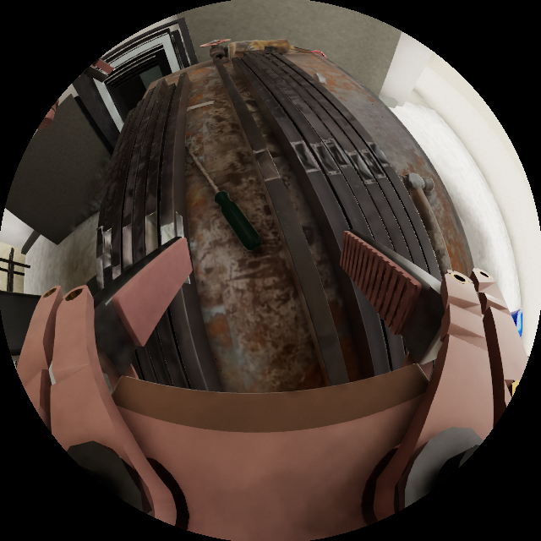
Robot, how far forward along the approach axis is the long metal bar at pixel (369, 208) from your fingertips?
75 millimeters.
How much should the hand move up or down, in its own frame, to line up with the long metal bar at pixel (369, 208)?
Up 15 millimeters.
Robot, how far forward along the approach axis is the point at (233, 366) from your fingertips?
20 millimeters.
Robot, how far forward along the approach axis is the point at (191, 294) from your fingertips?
54 millimeters.
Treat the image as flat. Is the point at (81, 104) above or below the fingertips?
Above.
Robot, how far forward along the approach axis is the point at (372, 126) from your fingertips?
217 millimeters.
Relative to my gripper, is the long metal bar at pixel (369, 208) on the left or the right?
Right.
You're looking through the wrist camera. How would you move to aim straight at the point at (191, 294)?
Left 78 millimeters and down 72 millimeters.
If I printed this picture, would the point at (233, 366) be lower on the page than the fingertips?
Yes.
